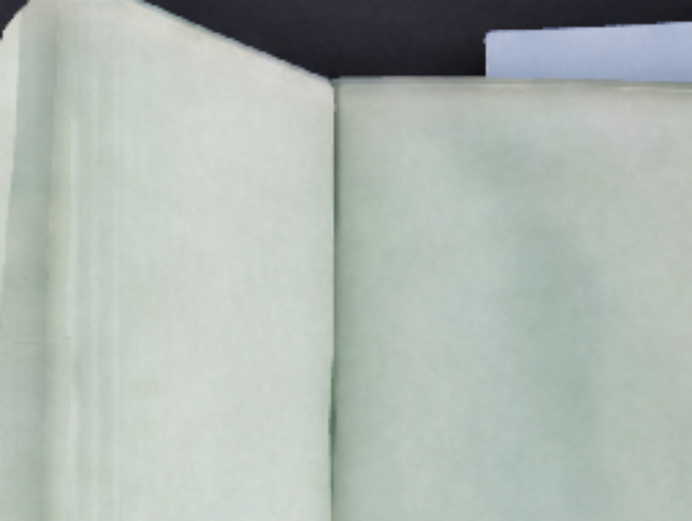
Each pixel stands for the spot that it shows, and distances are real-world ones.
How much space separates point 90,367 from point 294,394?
39mm

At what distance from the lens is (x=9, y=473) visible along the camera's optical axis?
0.180 meters

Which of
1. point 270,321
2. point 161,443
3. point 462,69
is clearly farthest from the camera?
point 462,69

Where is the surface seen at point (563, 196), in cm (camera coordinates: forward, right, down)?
(22.7, 3.2, -0.9)

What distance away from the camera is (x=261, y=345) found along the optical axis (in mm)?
208

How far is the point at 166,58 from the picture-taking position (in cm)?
19.9

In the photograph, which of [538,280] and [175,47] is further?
[538,280]

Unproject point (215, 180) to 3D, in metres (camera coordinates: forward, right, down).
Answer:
(0.206, -0.018, -0.011)

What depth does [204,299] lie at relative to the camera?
0.200 meters

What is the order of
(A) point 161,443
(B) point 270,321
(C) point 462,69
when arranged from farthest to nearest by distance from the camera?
1. (C) point 462,69
2. (B) point 270,321
3. (A) point 161,443

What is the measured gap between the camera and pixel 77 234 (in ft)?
0.608

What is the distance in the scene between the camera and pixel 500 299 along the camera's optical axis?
0.735ft

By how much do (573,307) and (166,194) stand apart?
66 mm

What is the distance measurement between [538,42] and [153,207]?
76 mm

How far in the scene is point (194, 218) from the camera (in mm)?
200

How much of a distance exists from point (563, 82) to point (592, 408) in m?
0.050

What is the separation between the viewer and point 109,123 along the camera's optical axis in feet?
0.626

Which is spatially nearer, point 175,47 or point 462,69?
point 175,47

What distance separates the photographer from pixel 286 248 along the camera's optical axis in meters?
0.215

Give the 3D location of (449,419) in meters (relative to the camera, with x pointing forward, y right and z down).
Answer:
(0.219, 0.015, 0.023)

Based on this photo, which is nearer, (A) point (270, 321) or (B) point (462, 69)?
(A) point (270, 321)

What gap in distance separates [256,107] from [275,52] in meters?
0.041

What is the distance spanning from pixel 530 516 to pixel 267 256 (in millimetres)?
54
